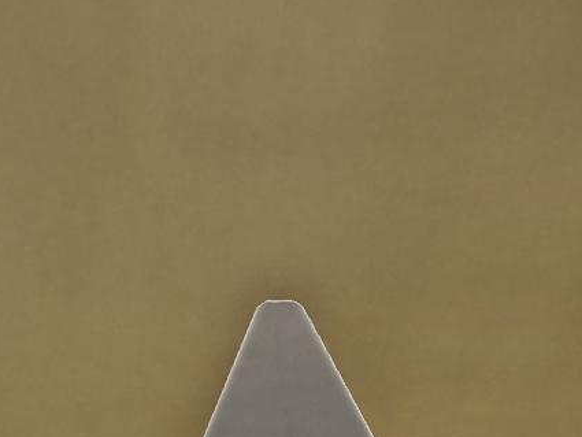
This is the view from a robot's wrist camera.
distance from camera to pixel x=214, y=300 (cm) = 11.5
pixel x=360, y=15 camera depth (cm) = 8.7
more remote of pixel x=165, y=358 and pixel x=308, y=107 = pixel x=165, y=358
